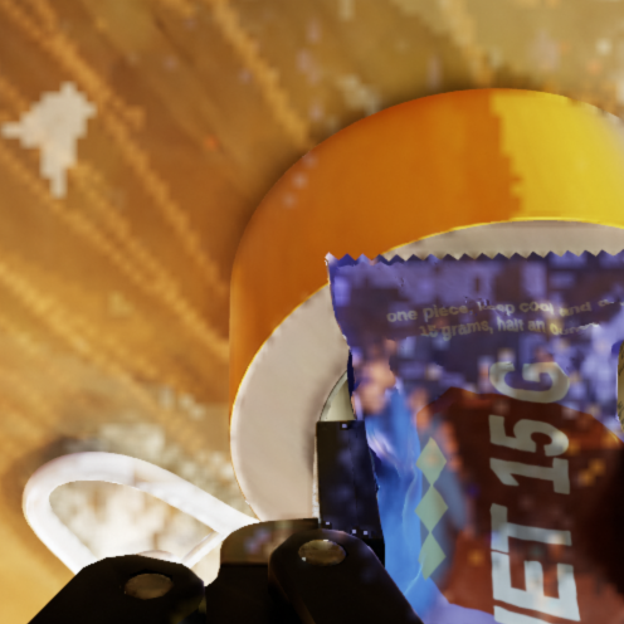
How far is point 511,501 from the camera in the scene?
15.6 cm

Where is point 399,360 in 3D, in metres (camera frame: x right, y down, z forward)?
(0.012, 0.007, 0.163)

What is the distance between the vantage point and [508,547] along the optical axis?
0.507 ft

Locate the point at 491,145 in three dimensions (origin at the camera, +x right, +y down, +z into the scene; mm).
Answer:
(36, -34, 227)

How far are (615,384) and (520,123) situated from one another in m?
0.086

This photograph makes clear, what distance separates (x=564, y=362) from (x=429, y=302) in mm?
21

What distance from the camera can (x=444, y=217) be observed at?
0.212m

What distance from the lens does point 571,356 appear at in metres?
0.163

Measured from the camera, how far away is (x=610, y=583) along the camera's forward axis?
154 millimetres

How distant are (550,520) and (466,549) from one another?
0.039 feet

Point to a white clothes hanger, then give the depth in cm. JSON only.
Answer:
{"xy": [61, 467], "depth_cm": 30.9}

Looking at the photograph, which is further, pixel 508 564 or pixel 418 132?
pixel 418 132

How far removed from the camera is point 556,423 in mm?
159

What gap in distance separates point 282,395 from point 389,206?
46mm

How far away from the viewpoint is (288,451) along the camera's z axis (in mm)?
247

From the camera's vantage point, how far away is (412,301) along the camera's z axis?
0.168m

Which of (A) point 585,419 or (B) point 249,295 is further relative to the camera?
(B) point 249,295

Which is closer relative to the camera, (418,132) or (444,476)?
(444,476)
